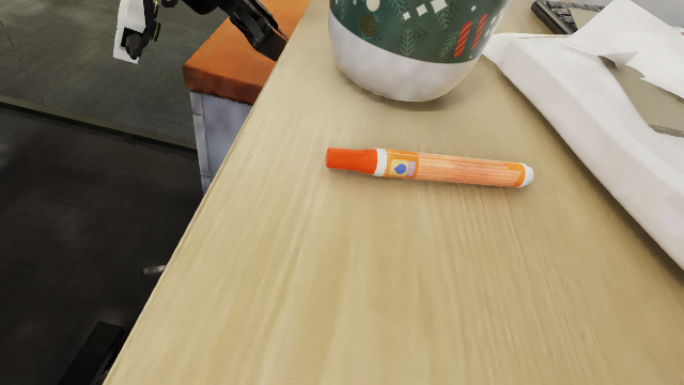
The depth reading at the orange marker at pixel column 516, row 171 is 21.8 cm.
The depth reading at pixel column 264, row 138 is 21.3 cm.
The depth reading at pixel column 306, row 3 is 73.1 cm.
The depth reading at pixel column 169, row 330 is 13.3 cm.
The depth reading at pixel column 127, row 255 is 87.8 cm.
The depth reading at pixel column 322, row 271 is 16.3 cm.
